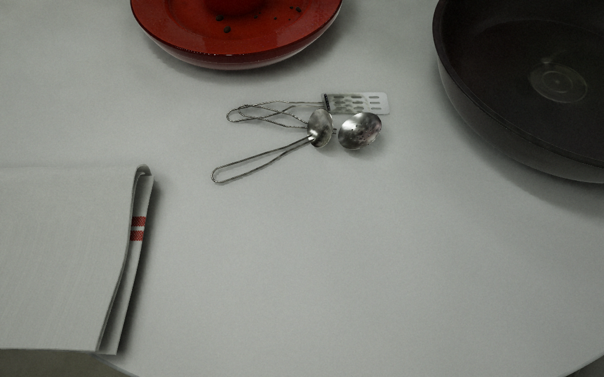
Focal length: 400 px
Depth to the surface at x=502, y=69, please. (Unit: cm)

46.3 centimetres

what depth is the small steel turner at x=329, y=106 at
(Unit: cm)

43.3 centimetres

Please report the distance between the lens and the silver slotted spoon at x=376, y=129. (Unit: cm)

39.8 centimetres

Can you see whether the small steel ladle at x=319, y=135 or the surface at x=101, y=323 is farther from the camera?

the small steel ladle at x=319, y=135

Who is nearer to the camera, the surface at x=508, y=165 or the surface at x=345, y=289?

the surface at x=345, y=289

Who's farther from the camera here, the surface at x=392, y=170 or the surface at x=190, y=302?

the surface at x=392, y=170

